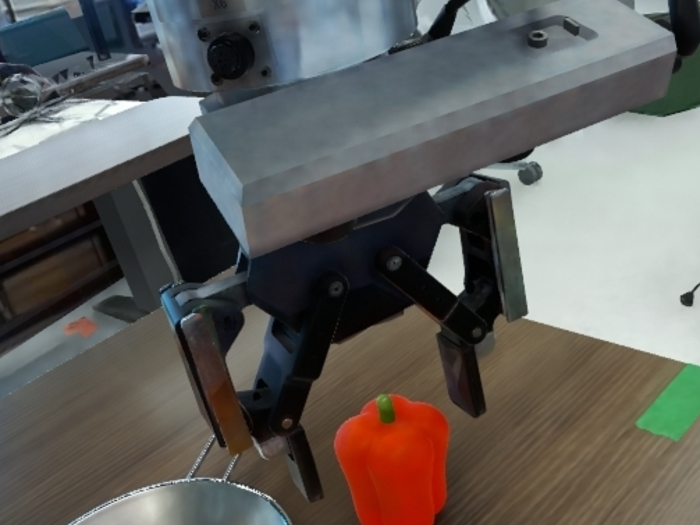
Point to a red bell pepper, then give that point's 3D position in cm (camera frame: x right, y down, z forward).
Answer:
(390,429), at (1.7, 7.1, 34.9)

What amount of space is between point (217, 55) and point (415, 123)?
69 mm

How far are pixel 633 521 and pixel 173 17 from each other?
0.903ft

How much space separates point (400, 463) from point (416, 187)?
16.2 cm

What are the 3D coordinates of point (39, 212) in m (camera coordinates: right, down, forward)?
(-0.188, -0.030, 0.503)

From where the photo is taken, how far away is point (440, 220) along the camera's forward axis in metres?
0.32

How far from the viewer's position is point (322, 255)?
0.30 meters

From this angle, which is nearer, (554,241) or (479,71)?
(479,71)

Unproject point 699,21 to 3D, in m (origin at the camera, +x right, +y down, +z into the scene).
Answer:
(0.101, -0.070, 0.237)

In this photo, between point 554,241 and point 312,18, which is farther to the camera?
point 554,241

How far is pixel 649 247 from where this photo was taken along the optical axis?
2007mm

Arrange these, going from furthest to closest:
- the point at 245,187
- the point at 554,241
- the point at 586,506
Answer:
the point at 554,241, the point at 586,506, the point at 245,187

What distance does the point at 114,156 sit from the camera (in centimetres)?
55.4

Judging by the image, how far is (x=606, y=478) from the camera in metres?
0.38

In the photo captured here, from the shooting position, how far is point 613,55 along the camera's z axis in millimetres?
221

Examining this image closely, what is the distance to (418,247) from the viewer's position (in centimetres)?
32.1

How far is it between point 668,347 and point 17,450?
1.41 m

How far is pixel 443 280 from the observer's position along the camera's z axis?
207.6 cm
